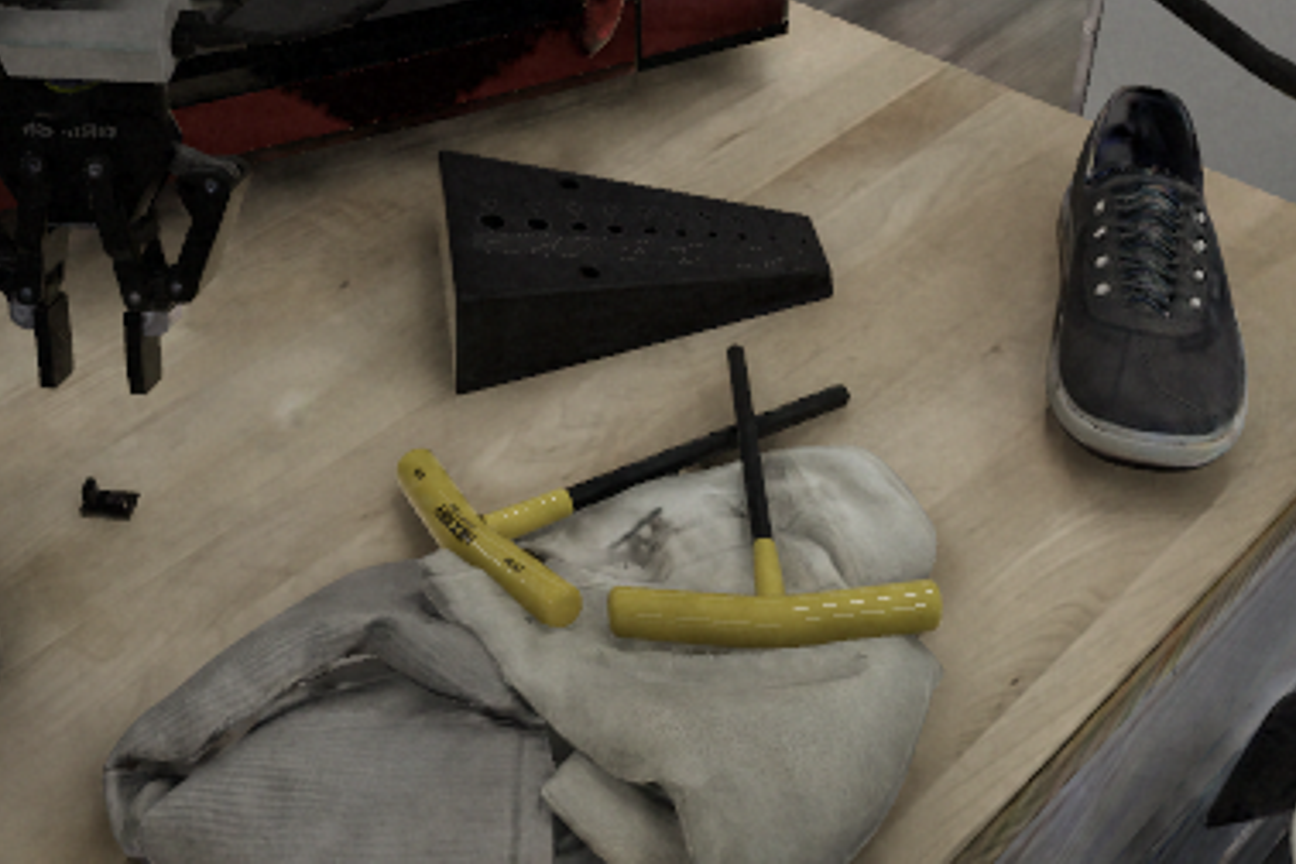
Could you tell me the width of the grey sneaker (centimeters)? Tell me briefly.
About 8.2 centimetres.
